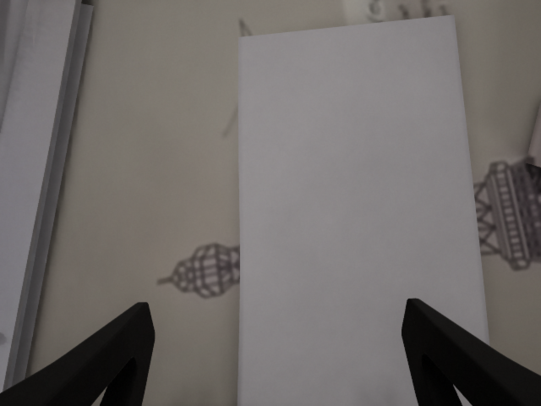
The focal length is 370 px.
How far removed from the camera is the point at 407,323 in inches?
4.15

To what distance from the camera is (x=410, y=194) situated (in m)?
0.171

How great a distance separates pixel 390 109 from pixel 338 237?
0.213ft

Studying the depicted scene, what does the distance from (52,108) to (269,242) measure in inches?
4.38

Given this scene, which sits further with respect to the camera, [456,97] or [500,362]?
[456,97]

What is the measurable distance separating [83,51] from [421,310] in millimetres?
184

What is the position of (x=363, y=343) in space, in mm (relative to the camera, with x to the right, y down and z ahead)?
(40, 61, 162)

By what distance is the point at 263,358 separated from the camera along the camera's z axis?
0.531 feet

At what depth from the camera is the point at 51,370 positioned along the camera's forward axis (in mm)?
71

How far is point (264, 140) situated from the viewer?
0.176m

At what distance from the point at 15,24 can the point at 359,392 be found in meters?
0.223

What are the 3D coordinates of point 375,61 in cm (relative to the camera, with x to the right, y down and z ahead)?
(5.0, -6.8, 17.9)

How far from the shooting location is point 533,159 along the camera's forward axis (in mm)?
171

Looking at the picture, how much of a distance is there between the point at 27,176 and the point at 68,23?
71 millimetres

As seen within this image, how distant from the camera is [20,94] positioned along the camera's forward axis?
0.519ft

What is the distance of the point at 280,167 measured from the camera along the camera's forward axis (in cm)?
17.4

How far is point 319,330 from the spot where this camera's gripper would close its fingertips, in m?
0.062

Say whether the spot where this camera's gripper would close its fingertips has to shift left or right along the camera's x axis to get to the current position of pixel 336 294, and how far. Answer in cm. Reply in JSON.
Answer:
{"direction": "right", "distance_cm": 2.7}

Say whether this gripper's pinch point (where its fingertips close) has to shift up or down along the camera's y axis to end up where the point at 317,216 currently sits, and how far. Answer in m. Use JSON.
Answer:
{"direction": "up", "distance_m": 0.027}

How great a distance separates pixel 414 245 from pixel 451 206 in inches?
0.98

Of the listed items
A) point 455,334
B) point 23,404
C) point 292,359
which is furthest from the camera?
point 292,359

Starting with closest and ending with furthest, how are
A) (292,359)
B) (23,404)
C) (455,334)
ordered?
(23,404), (455,334), (292,359)

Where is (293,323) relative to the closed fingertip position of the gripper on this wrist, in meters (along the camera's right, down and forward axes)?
(0.008, 0.020, 0.055)

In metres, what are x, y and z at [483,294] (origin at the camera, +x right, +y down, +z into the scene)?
(0.094, 0.040, 0.165)

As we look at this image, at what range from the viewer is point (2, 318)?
0.497ft

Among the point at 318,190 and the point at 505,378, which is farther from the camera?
the point at 318,190
